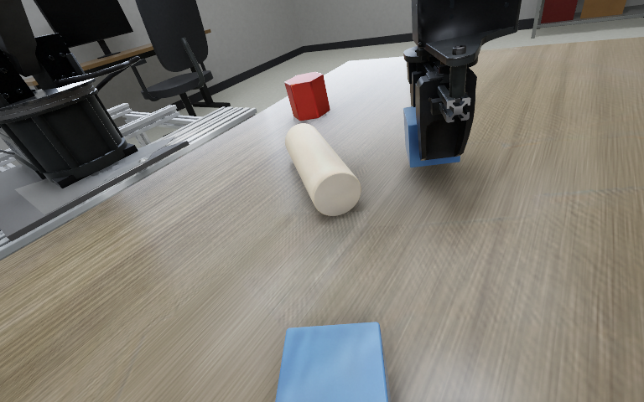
**Question:** Estimate depth: the red hexagonal block located at <305, 85>. Report lengths in metres. Return JSON.
**Answer:** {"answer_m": 0.313}

**Question:** Which has the larger distance to the camera, the surface at <482, 170> or the surface at <376, 106>? Return JSON.
**Answer:** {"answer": "surface at <376, 106>"}

**Question:** What is the depth value of the surface at <44, 157> (metres)? Return JSON.
**Answer:** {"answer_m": 0.312}

**Question:** Determine whether the surface at <568, 341> is located at a distance greater than 0.08 metres from the camera. Return JSON.
**Answer:** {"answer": true}

**Question:** Would you say the surface at <194, 280> is behind the surface at <273, 356>, depth-wise, from the camera's view? Return JSON.
**Answer:** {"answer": true}

**Question:** Give me the range from the camera to the surface at <612, 150>. Report lengths in metres. Return JSON.
**Answer:** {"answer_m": 0.184}

